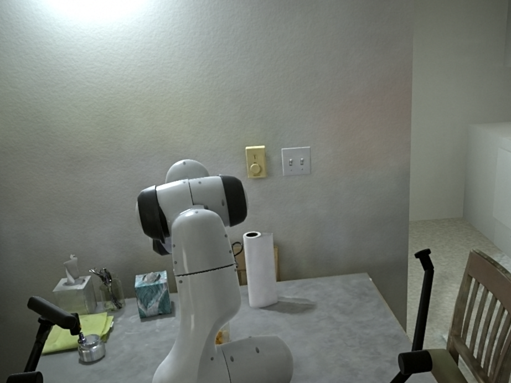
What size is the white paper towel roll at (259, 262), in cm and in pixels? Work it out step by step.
Real size ≈ 28.5 cm
Edges: (257, 231), (263, 306)
Apparent size = √((263 - 257)² + (306 - 231)²) = 75 px
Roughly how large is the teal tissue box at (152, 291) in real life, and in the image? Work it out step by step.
Real size ≈ 16.0 cm
Edges: (149, 273), (156, 315)
Apparent size = √((156 - 149)² + (315 - 273)²) = 43 px
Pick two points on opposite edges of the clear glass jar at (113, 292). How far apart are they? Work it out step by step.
Real size ≈ 8.4 cm
Edges: (100, 295), (123, 291)
Apparent size = √((123 - 100)² + (295 - 291)²) = 23 px
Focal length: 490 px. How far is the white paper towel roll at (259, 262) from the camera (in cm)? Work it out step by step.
Depth = focal length × real size / apparent size = 490 × 28.5 / 75 = 186.2 cm
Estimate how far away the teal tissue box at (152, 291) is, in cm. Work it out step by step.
Depth = focal length × real size / apparent size = 490 × 16.0 / 43 = 182.3 cm
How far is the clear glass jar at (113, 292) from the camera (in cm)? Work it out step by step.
Depth = focal length × real size / apparent size = 490 × 8.4 / 23 = 179.0 cm
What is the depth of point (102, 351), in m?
1.59
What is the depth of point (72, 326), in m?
1.09
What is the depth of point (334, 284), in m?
1.98
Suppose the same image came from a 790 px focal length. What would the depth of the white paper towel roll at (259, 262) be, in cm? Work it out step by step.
Depth = focal length × real size / apparent size = 790 × 28.5 / 75 = 300.2 cm
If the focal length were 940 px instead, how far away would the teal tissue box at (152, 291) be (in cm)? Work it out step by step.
Depth = focal length × real size / apparent size = 940 × 16.0 / 43 = 349.8 cm
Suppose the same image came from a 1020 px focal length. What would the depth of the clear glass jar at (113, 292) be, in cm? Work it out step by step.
Depth = focal length × real size / apparent size = 1020 × 8.4 / 23 = 372.5 cm
